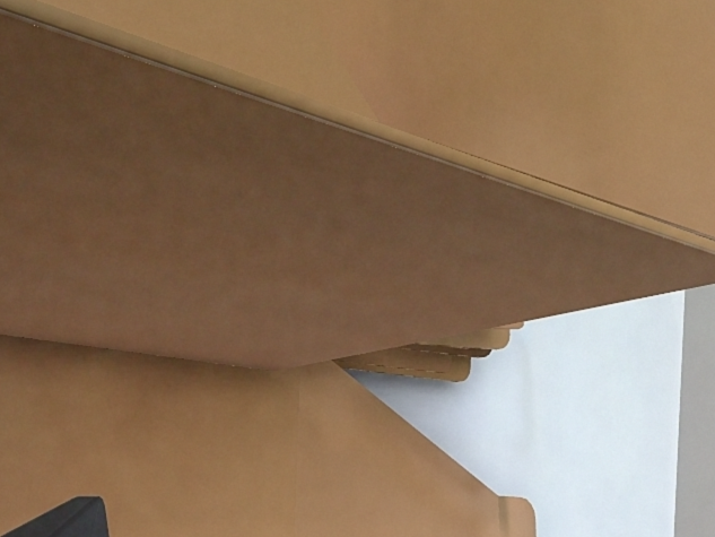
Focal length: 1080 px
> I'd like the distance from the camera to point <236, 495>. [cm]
29.2 cm
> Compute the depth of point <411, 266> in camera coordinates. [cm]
19.2 cm
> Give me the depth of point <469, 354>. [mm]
366 mm
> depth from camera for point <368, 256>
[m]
0.186 m
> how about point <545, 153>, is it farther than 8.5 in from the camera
no
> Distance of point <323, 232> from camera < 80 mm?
no
